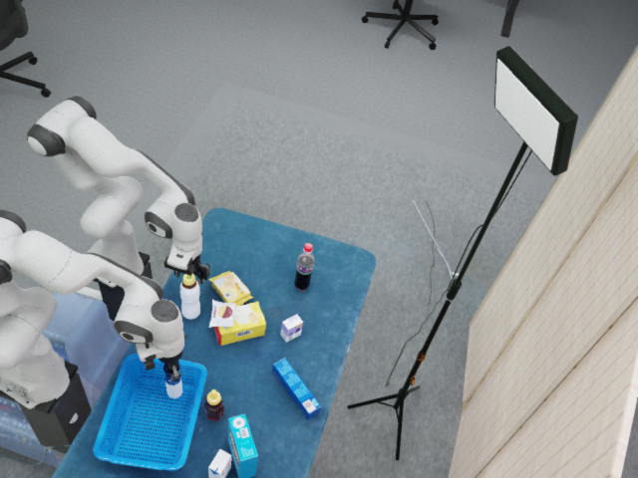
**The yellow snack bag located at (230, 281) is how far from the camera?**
2.34 m.

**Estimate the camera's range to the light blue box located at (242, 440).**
1.83 m.

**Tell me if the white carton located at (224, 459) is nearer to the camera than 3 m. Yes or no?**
Yes.

